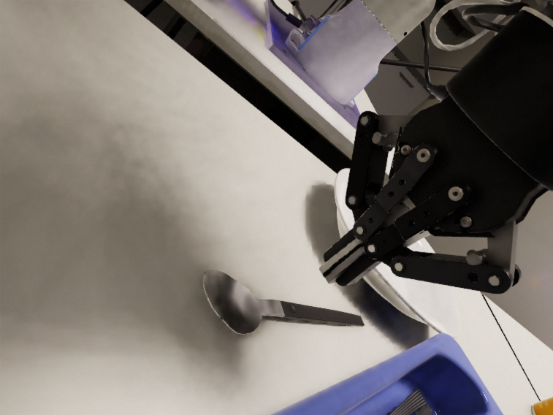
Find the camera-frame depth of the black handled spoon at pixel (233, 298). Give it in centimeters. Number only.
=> 25.6
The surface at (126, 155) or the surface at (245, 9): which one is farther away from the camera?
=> surface at (245, 9)
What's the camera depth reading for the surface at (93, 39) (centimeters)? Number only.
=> 33.2
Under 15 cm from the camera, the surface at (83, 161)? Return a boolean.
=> false
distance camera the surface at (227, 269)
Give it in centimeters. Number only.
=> 27.2
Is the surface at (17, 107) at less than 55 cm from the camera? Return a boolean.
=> true
